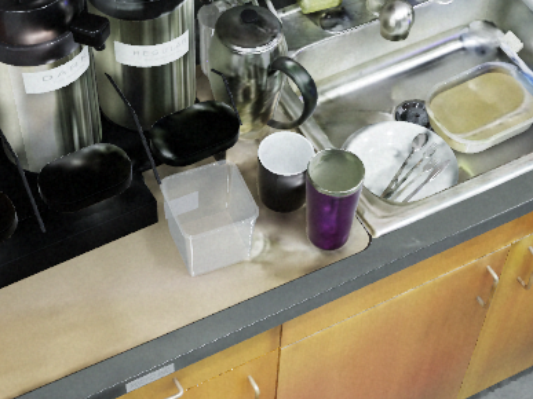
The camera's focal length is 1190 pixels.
> Tell me: the clear container at x=223, y=202 or the cabinet door at x=417, y=350, which is nearer the camera?
[a] the clear container
[b] the cabinet door
[a]
> What distance is there between the cabinet door at x=417, y=350 and the purple tumbler at x=325, y=208?
[a] 0.36 m
[b] 0.57 m
[c] 0.23 m
[b]
> how wide is the purple tumbler at x=325, y=208, more than 0.037 m?
[a] No
[b] Yes
[b]
> From where the camera stands, is the purple tumbler at x=325, y=208 or the plastic container at x=479, y=91 closer?
[a] the plastic container
[b] the purple tumbler
[b]
